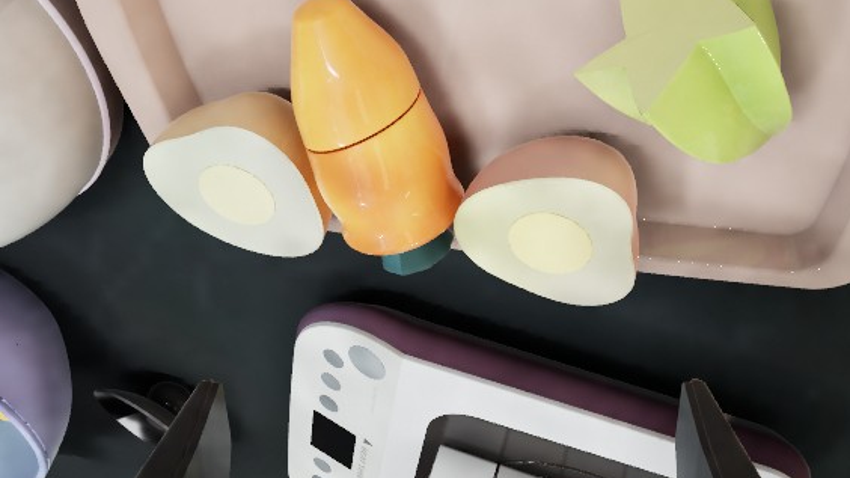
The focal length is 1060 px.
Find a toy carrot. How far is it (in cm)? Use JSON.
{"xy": [380, 201], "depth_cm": 27.6}
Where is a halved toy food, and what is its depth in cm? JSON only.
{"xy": [567, 214], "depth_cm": 27.3}
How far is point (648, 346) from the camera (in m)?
0.357
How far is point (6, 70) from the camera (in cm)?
28.0
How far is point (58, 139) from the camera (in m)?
0.300
